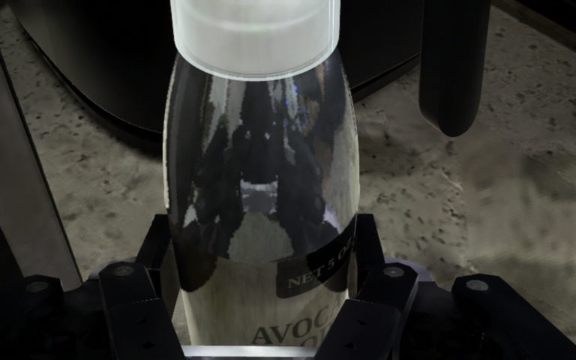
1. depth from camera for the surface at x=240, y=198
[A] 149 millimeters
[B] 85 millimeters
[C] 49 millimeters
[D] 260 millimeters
A
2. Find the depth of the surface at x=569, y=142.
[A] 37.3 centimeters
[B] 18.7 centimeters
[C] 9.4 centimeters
A
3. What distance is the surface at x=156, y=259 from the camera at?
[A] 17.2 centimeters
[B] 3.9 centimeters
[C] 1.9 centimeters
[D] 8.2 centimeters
A
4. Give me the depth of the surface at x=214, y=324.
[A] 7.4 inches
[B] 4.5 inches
A
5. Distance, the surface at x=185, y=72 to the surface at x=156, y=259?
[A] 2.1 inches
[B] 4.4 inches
A
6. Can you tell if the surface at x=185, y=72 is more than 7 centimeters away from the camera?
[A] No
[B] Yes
B
